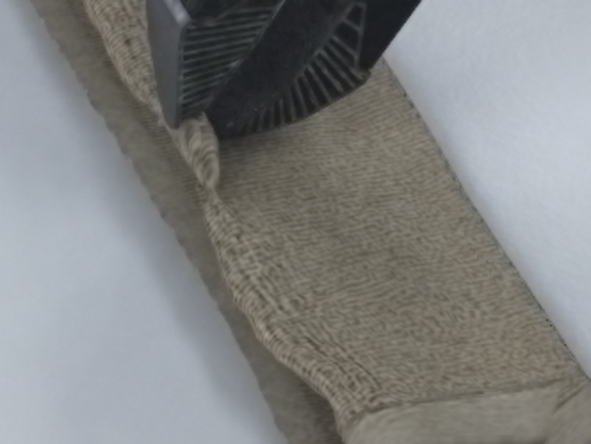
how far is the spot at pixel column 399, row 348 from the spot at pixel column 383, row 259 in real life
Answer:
3.7 centimetres
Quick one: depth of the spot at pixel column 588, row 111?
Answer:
98.1 centimetres
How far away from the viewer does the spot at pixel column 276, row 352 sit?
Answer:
86.8 centimetres
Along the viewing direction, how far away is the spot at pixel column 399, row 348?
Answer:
87.5 centimetres
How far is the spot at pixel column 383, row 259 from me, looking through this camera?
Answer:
90.2 centimetres
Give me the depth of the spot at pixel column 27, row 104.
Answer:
98.0 centimetres
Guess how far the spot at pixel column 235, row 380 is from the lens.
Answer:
89.7 centimetres
